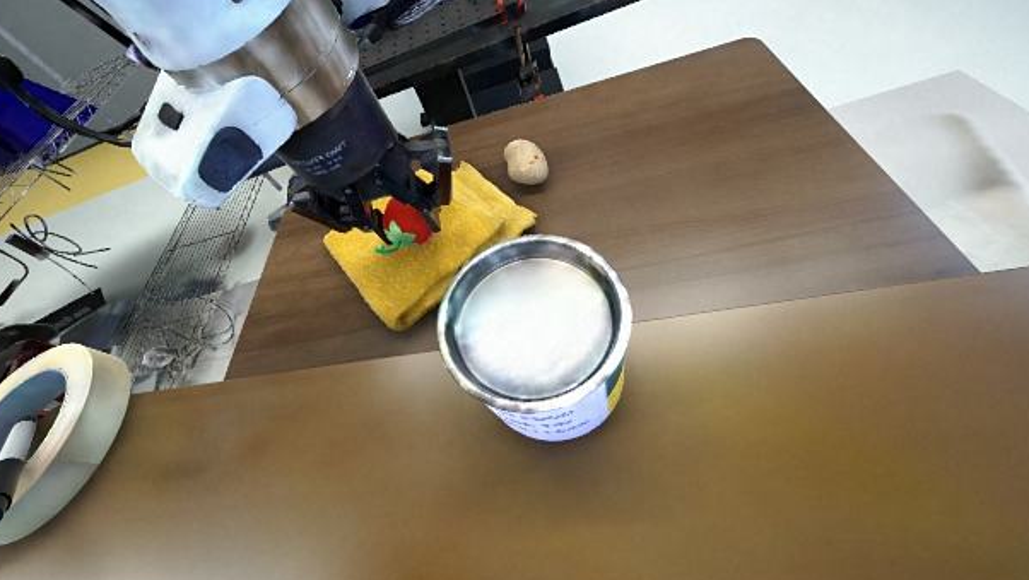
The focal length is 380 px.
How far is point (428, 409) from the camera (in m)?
0.184
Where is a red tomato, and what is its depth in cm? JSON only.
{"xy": [400, 230], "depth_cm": 35.1}
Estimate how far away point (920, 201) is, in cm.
95.4
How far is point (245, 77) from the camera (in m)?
0.171
